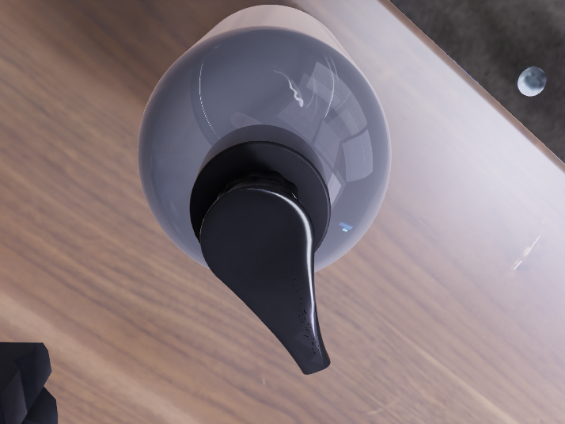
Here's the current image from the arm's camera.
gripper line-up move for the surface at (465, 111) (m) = right by 0.072, up by 0.000
